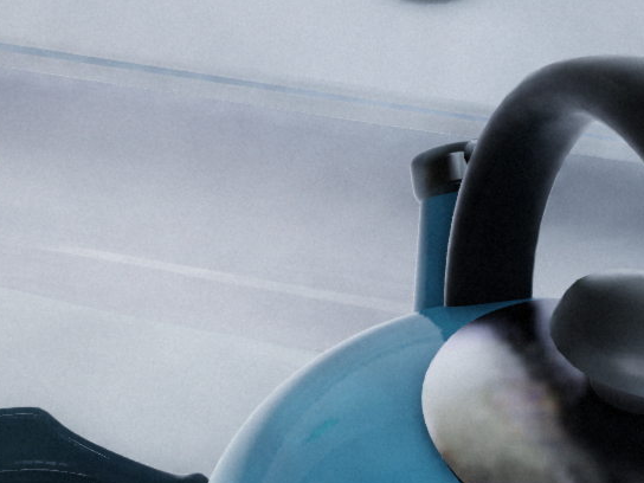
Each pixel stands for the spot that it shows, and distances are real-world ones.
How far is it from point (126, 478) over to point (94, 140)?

Somewhere around 14.3 cm.

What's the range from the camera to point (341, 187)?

Estimated at 57.1 cm.

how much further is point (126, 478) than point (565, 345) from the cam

15.5 cm farther.

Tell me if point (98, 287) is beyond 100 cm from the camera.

No

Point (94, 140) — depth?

57.9 cm or so.

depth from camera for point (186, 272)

That's 59.3 cm.

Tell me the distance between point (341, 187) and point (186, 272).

Around 7.0 cm, point to point.

